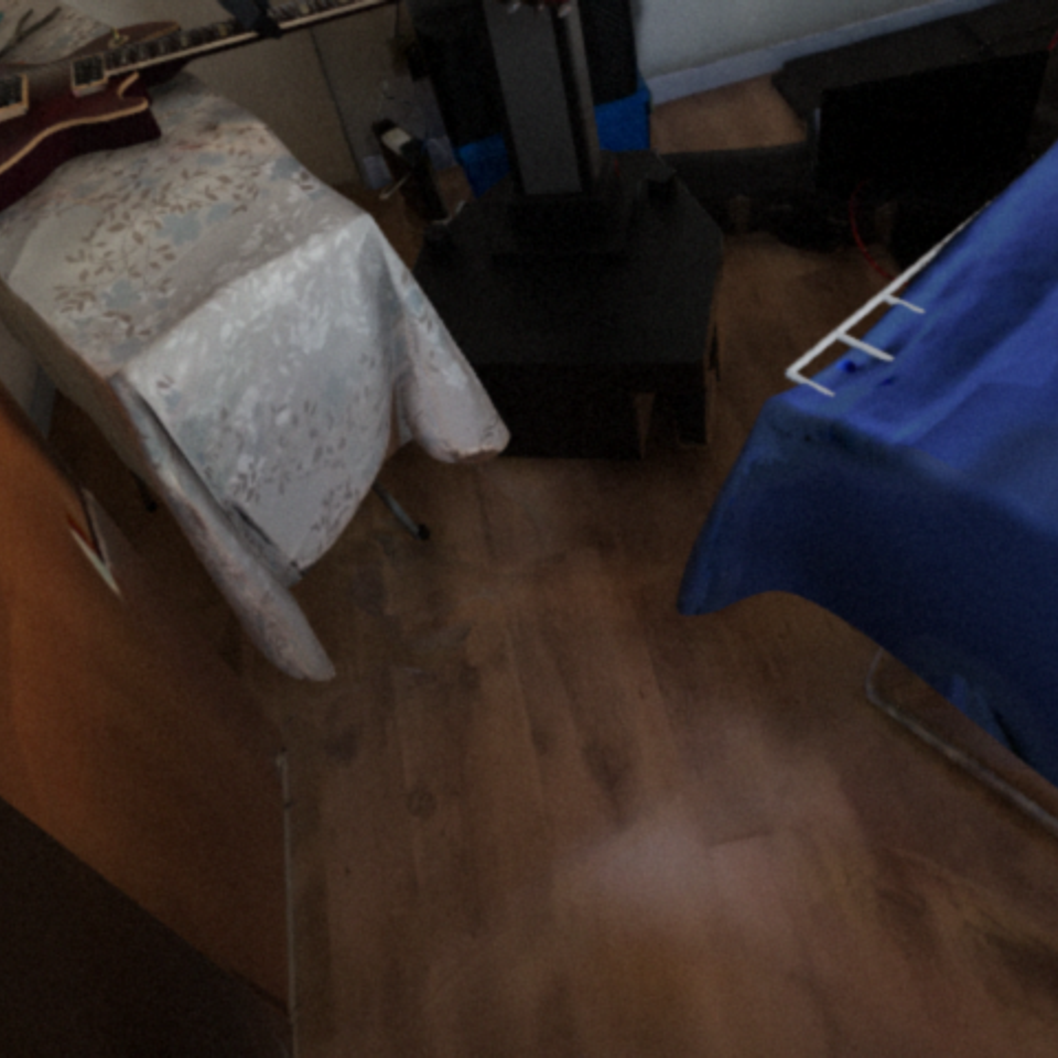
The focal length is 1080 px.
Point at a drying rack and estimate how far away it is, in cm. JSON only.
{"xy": [882, 657], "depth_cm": 158.1}
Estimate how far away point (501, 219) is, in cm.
210.6
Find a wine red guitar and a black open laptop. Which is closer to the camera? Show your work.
Wine red guitar: at (1, 111), depth ≈ 133.8 cm
Black open laptop: at (955, 131), depth ≈ 202.1 cm
Depths: 133.8 < 202.1
Closer to the camera: wine red guitar
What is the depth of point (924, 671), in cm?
104.9
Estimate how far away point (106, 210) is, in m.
1.28
